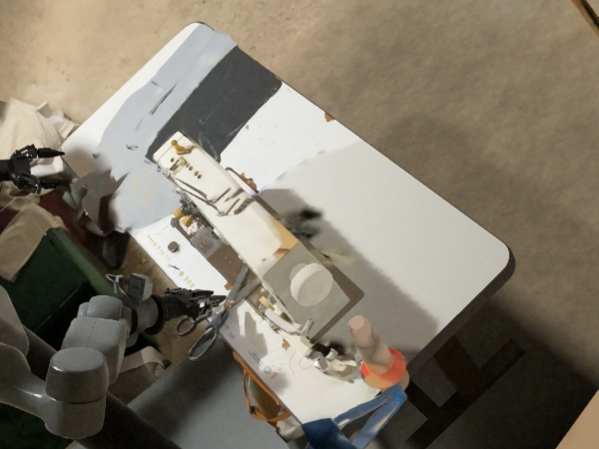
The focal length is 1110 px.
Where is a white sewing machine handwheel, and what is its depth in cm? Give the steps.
Position in the image: (308, 292)
Endpoints: (310, 264), (310, 305)
Span in pixels = 305 - 264 = 41 px
True span ~ 7.7 cm
Depth = focal length * true span / span in pixels = 1110 * 7.7 / 41 = 208.5 cm
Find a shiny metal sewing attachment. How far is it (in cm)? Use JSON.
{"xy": [322, 363], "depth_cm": 205.8}
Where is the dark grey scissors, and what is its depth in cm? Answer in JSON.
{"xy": [236, 297], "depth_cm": 228.7}
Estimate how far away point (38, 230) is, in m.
3.233
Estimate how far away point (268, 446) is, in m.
2.667
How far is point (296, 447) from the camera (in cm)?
263.6
